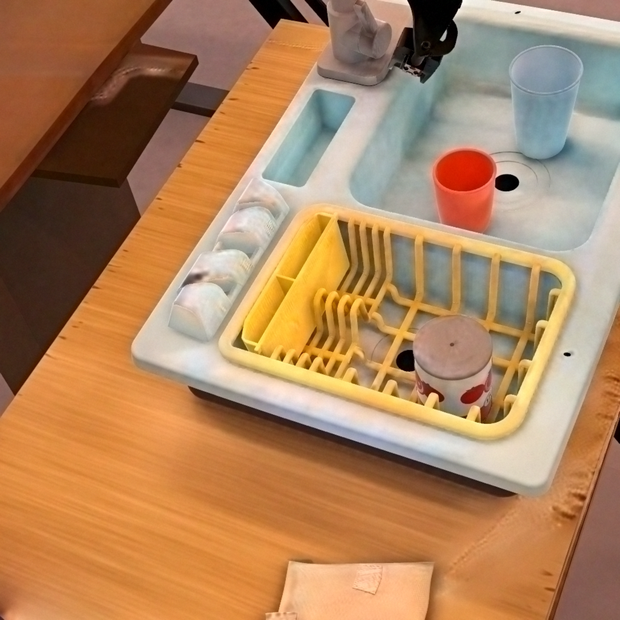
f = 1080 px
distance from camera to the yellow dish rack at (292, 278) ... 69.3 cm
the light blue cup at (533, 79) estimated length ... 8.0 cm
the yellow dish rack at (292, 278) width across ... 18.7 cm
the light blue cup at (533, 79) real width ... 4.5 cm
